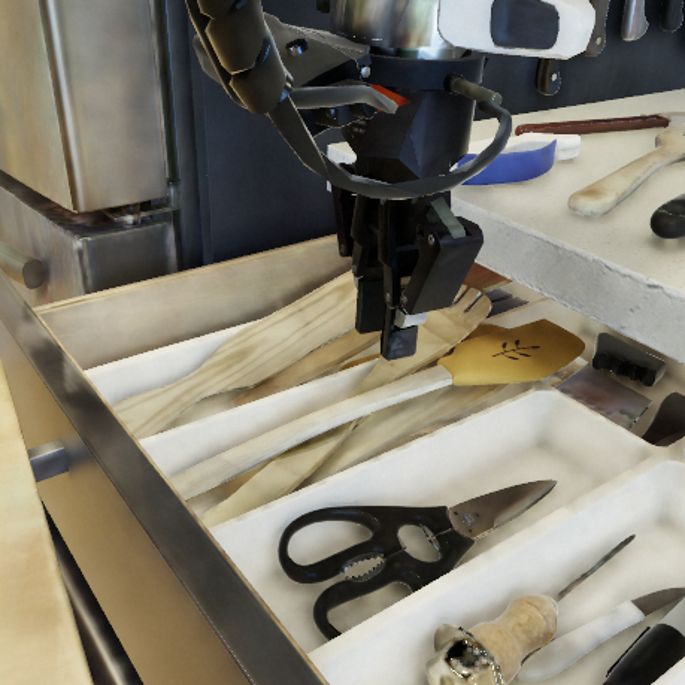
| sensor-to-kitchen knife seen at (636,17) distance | 76 centimetres. |
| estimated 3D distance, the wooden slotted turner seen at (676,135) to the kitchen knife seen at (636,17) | 18 centimetres. |
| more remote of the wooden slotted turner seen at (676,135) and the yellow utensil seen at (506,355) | The wooden slotted turner. |
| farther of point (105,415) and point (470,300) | Point (470,300). |
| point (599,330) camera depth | 67 centimetres. |
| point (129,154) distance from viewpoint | 56 centimetres. |
